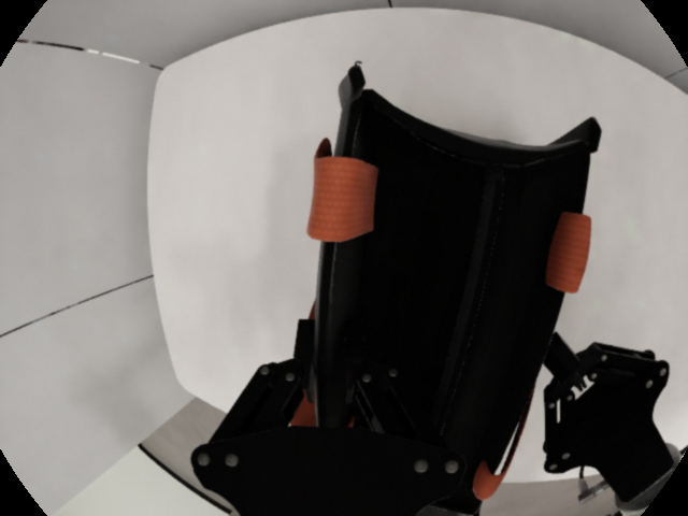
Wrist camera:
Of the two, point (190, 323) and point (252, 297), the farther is point (190, 323).
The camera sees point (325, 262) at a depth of 9.3cm.
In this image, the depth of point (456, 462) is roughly 6.4cm.
